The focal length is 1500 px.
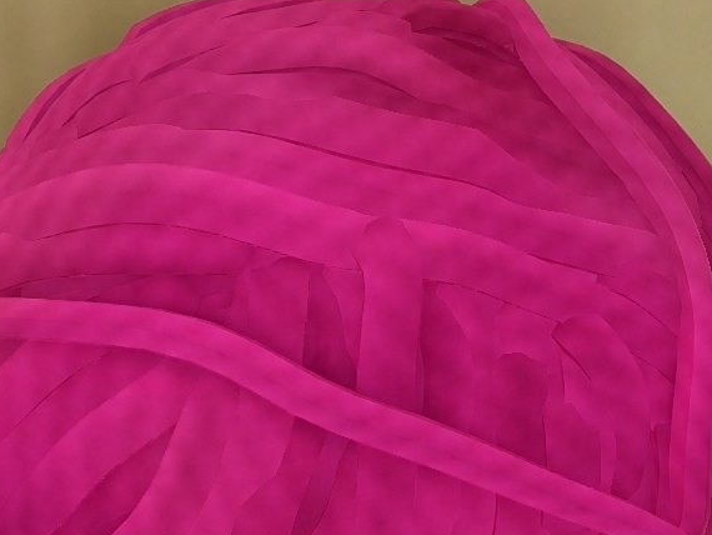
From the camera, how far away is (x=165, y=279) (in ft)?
0.264

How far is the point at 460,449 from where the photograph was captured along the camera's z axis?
0.079 m

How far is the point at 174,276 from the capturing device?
0.265 feet

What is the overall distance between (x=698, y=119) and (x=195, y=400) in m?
0.102

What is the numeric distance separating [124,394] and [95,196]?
0.43 inches

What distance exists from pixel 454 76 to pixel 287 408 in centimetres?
2.1

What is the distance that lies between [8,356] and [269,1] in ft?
0.083

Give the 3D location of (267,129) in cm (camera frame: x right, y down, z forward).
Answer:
(-0.5, -0.7, 8.1)

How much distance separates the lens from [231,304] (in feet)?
0.263

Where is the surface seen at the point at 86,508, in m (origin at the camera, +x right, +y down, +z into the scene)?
(-0.015, 0.013, 0.081)

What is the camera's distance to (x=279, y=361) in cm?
7.7

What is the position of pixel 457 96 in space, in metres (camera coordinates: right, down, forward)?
(0.006, -0.009, 0.083)

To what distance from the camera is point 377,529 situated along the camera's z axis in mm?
80

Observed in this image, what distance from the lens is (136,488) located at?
0.264 ft

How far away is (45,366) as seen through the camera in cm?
8.1

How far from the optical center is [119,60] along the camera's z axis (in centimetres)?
8.6
